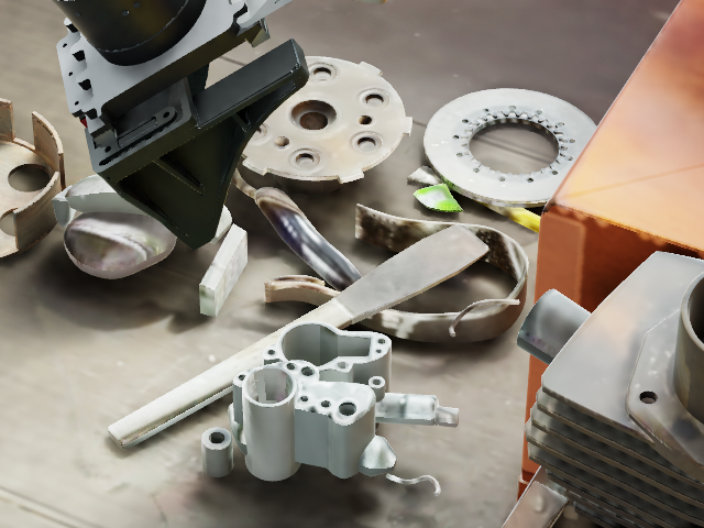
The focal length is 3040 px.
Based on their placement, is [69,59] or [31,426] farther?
[31,426]

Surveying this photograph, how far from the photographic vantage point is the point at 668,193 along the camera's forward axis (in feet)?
4.795

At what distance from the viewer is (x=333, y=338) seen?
163.3 centimetres

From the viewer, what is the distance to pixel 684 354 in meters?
1.334

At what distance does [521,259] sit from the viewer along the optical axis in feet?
5.644

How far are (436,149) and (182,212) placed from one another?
0.482 metres

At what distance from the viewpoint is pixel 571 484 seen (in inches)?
55.04

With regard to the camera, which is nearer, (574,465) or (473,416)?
(574,465)

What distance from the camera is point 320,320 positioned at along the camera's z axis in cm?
168.5

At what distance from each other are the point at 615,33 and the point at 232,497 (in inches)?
17.89

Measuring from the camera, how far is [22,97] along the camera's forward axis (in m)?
1.854

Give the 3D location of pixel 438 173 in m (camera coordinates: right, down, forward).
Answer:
(0.051, -0.053, 1.791)

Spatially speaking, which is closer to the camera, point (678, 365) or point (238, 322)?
point (678, 365)

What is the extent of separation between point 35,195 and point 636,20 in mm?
403

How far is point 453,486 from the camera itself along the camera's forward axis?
1.623m

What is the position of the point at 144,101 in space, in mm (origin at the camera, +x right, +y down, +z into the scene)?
(-89, -70, 1307)

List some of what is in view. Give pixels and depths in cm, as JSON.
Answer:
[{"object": "curved strap", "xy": [426, 328], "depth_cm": 169.4}, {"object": "yellow utility knife", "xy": [526, 219], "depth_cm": 176.9}, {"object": "steel clutch plate disc", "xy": [535, 106], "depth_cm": 184.1}, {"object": "flat scraper", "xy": [407, 272], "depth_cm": 170.8}]

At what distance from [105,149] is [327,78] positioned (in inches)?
20.34
